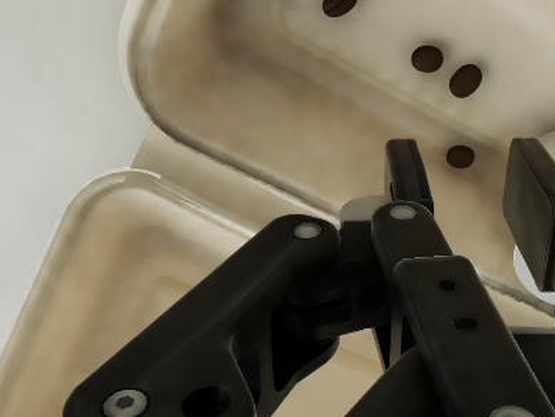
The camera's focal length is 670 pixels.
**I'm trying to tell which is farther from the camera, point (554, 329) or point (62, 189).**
Point (62, 189).

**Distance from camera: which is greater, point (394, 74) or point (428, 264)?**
Point (394, 74).

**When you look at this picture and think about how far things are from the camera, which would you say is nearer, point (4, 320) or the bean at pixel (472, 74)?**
The bean at pixel (472, 74).

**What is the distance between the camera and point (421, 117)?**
Roughly 23.5 cm.

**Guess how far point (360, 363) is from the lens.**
Roughly 24.7 cm.

